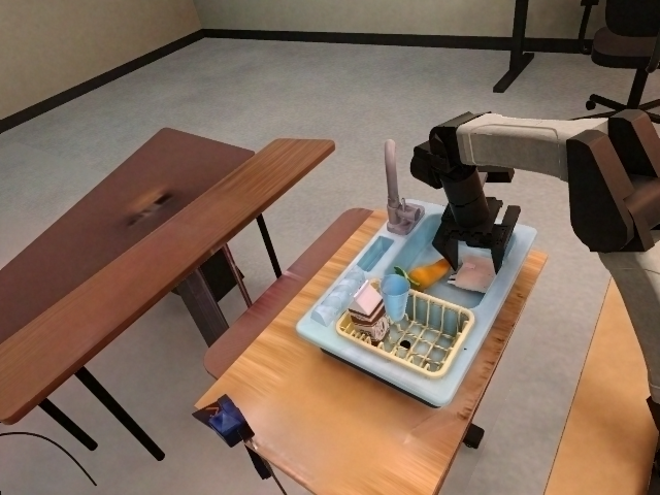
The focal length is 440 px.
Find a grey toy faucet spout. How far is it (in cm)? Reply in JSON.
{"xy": [393, 173], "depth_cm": 77.9}
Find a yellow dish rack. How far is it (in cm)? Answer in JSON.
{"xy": [342, 331], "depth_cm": 68.4}
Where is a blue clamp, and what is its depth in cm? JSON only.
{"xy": [222, 419], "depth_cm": 62.8}
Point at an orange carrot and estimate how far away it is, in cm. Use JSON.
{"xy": [419, 284], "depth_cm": 75.4}
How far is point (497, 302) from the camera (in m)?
0.69
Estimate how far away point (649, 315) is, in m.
0.47
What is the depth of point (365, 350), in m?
0.66
